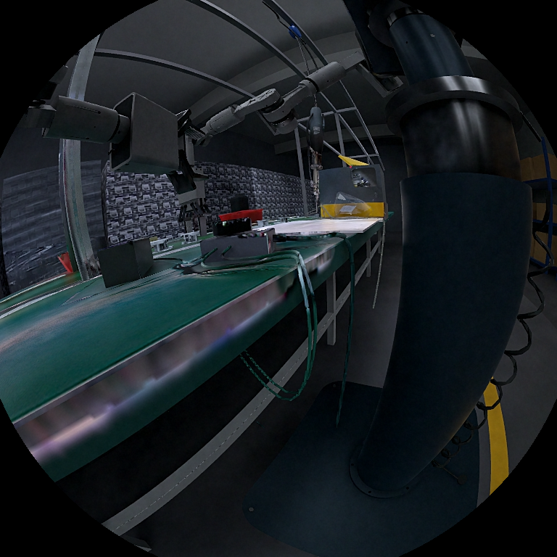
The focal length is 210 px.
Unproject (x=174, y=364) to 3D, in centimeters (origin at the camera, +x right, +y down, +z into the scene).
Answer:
(-4.9, 4.0, 8.4)

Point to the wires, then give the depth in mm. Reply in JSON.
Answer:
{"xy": [280, 253], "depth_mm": 184}

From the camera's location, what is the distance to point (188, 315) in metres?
0.105

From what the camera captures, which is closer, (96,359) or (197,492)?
(96,359)

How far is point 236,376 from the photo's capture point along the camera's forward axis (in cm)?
104.6

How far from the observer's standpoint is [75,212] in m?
0.236

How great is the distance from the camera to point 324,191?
1011 millimetres

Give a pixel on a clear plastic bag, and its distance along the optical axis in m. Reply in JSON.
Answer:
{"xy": [344, 204], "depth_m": 0.940}

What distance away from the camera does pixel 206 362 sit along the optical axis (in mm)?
100

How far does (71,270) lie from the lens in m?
0.512

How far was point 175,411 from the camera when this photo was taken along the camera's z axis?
2.594 feet

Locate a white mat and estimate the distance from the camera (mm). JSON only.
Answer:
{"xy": [328, 230], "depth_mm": 401}

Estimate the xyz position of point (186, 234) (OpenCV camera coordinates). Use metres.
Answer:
(-0.271, -0.129, 0.563)

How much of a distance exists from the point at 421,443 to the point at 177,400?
0.968ft

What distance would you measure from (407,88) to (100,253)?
346 millimetres

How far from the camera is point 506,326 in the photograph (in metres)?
0.101

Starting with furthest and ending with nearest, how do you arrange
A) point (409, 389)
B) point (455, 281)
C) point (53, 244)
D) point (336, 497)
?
point (53, 244) > point (336, 497) > point (409, 389) > point (455, 281)

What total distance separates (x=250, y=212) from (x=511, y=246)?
4.594 feet

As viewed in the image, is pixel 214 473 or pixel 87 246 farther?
pixel 214 473

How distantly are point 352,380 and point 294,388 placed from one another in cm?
29.4
